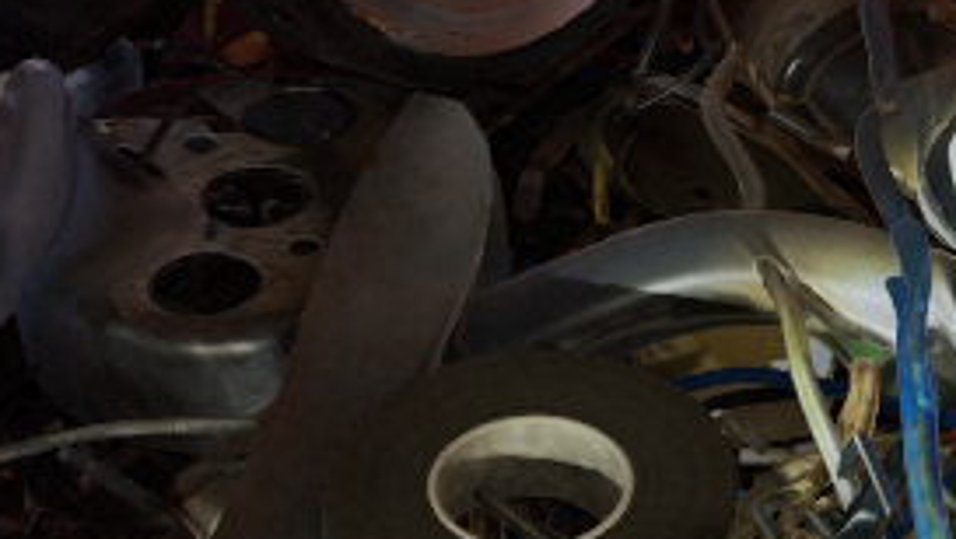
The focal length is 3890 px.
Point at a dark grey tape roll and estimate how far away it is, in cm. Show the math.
Location: (642, 428)
Edge pixels: (322, 525), (734, 525)
Size in pixels = 734 - 322 = 412 px
True size ≈ 7.0 cm
Depth = focal length * true size / size in pixels = 3890 * 7.0 / 412 = 66.1 cm
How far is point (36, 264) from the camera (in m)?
0.776
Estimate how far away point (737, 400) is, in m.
0.745
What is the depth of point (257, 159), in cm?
79.6
